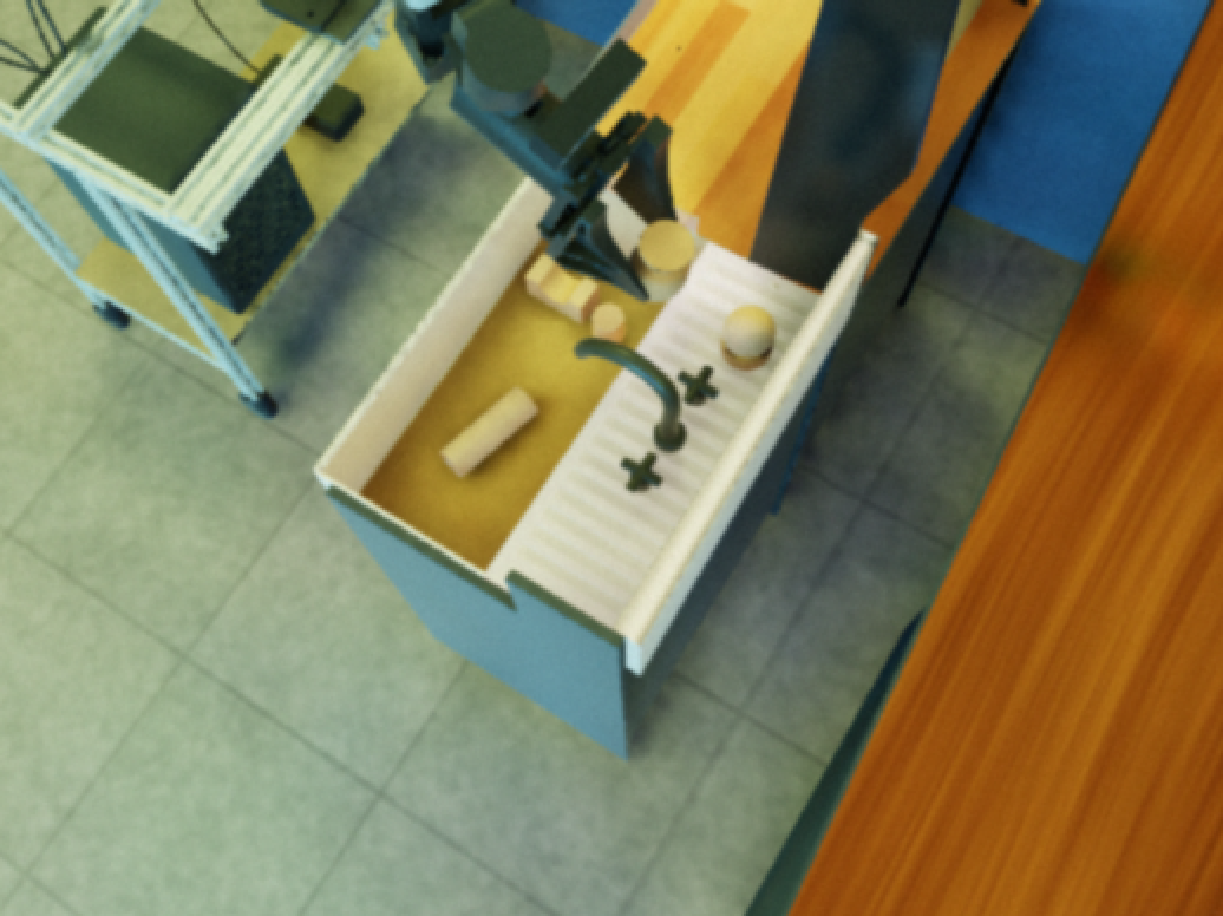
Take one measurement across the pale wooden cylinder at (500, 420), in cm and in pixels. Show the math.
True size ≈ 9.2 cm
Edge pixels: (448, 466), (529, 396)
Apparent size = √((529 − 448)² + (466 − 396)²) = 107 px
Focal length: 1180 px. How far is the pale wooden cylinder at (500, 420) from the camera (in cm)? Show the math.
Depth = focal length × true size ÷ apparent size = 1180 × 9.2 ÷ 107 = 101.5 cm
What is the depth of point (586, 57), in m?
1.715
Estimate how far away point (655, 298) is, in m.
0.911
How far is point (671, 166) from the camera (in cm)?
100.9
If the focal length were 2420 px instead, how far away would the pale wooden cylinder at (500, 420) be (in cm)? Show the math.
Depth = focal length × true size ÷ apparent size = 2420 × 9.2 ÷ 107 = 208.1 cm
